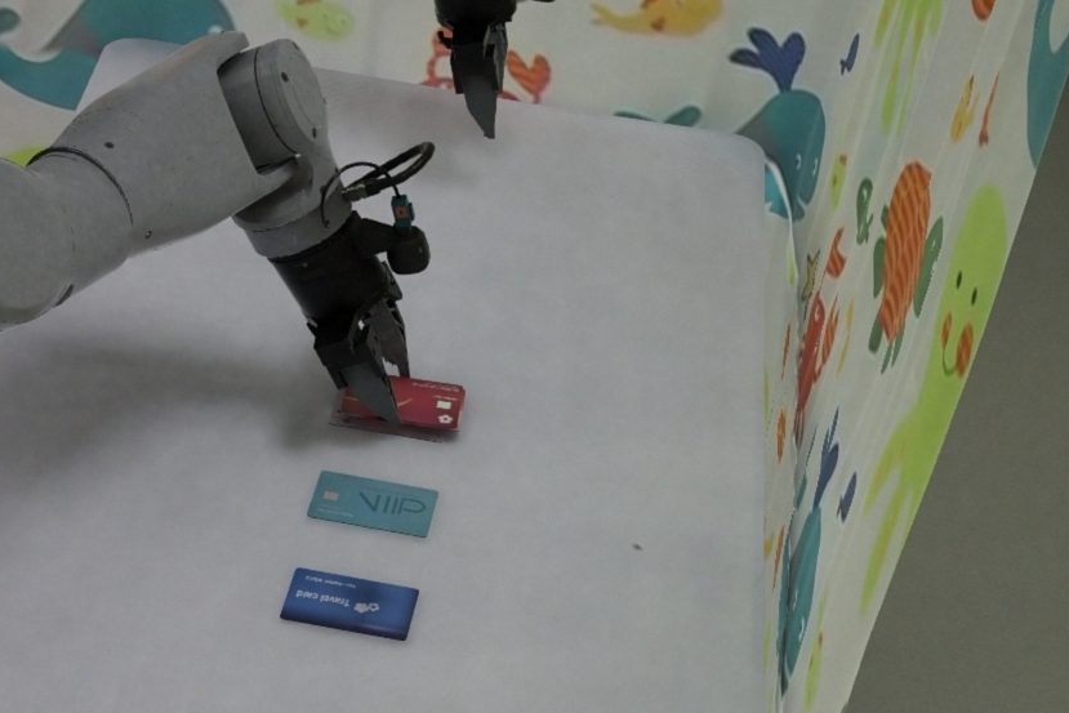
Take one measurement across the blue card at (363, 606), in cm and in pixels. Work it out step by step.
Real size: about 8.5 cm
Edges: (287, 592), (412, 615)
Size in the image = sqrt((412 - 287)^2 + (615 - 592)^2) = 127 px
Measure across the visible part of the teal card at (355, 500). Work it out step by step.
Real size: about 8.6 cm
Edges: (313, 493), (433, 514)
Size in the image = sqrt((433 - 313)^2 + (514 - 493)^2) = 122 px
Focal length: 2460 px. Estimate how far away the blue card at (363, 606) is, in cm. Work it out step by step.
Depth = focal length * real size / size in the image = 2460 * 8.5 / 127 = 164.6 cm
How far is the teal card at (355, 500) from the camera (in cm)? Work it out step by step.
Depth = focal length * real size / size in the image = 2460 * 8.6 / 122 = 173.4 cm
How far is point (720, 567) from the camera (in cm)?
174.7
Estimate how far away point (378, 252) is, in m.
1.731
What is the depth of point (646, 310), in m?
1.991
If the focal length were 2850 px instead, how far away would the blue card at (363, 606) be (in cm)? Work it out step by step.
Depth = focal length * real size / size in the image = 2850 * 8.5 / 127 = 190.7 cm
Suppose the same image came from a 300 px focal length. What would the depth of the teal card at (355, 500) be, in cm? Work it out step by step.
Depth = focal length * real size / size in the image = 300 * 8.6 / 122 = 21.1 cm
